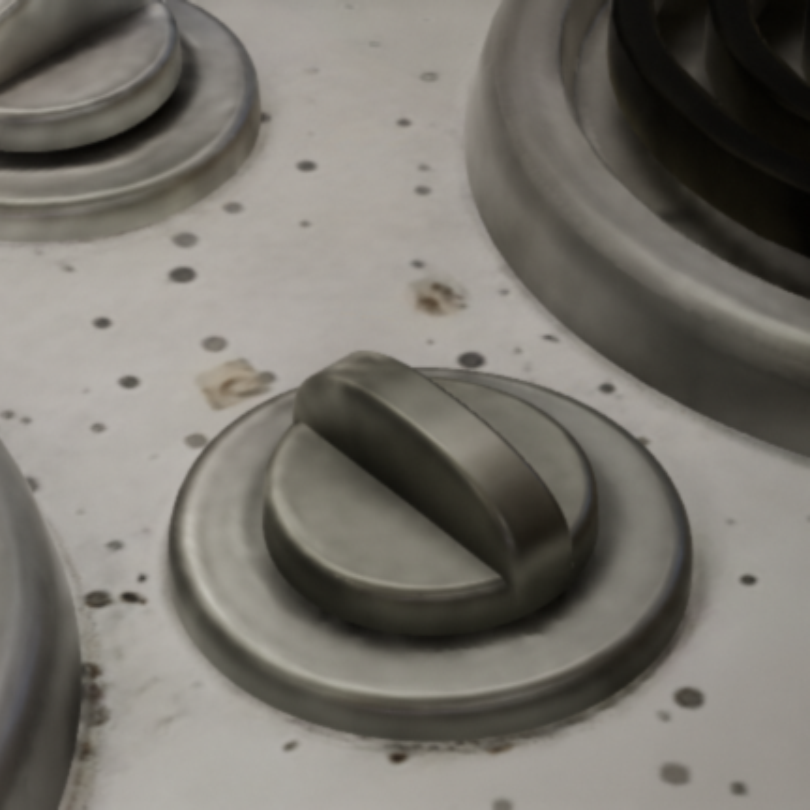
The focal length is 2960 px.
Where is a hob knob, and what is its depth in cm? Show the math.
Location: (405, 490)
Endpoints: (270, 459), (590, 555)
Apparent size = √((590 - 270)² + (555 - 459)²) = 334 px
Real size ≈ 3.4 cm
Distance = focal length · real size / apparent size = 2960 · 3.4 / 334 = 30.1 cm
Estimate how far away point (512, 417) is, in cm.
30.5
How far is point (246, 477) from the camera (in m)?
0.308
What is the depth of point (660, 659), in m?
0.291
